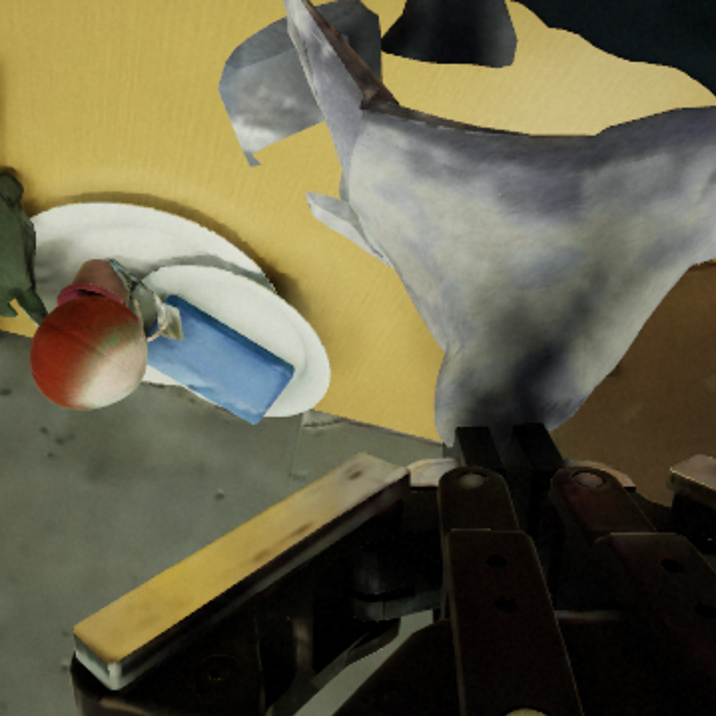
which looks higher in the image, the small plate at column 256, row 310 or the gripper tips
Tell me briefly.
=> In the image, the small plate at column 256, row 310 appears higher than the gripper tips.
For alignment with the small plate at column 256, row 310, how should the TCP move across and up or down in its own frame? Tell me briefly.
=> Move 10.9 centimetres left and 7.9 centimetres down.
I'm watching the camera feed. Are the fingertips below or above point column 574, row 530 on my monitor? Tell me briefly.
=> In the picture, the fingertips are above point column 574, row 530.
